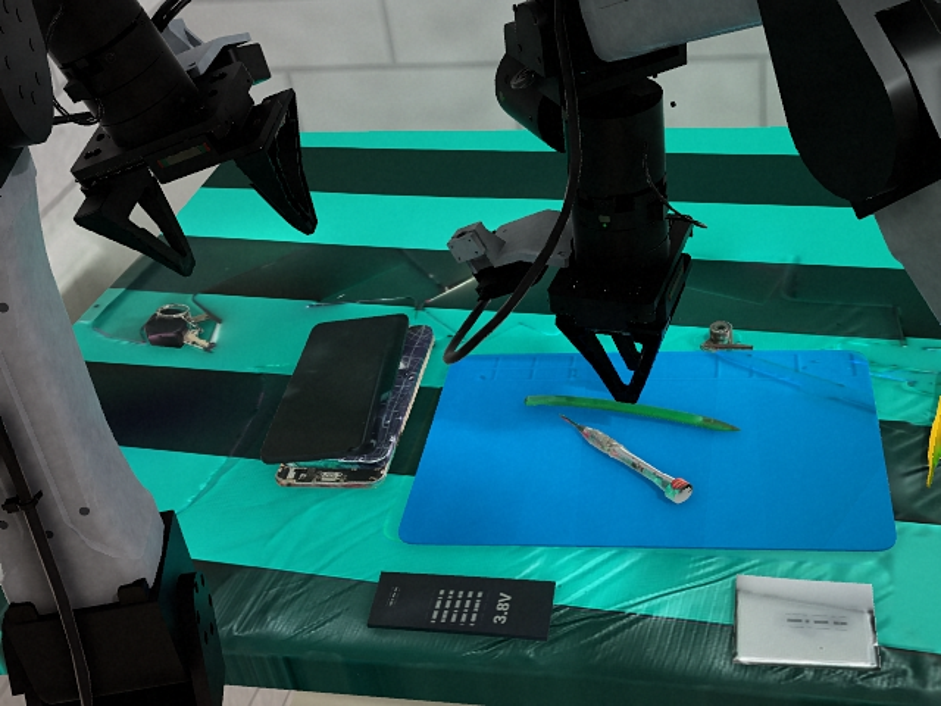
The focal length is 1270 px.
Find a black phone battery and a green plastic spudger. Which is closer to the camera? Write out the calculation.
Black phone battery: pixel (427, 611), depth ≈ 72.3 cm
Green plastic spudger: pixel (621, 406), depth ≈ 83.8 cm
Comparison: 72.3 < 83.8
Closer: black phone battery
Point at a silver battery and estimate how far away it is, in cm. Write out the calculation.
Position in the image: (793, 627)
Endpoints: (733, 619), (876, 627)
Apparent size = √((876 − 733)² + (627 − 619)²) = 143 px
True size ≈ 7.3 cm
Distance = focal length × true size ÷ apparent size = 1270 × 7.3 ÷ 143 = 64.8 cm
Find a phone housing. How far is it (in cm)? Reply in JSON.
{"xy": [325, 480], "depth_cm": 82.7}
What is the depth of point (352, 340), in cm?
92.8
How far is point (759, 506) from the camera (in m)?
0.76
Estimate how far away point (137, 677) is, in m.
0.56
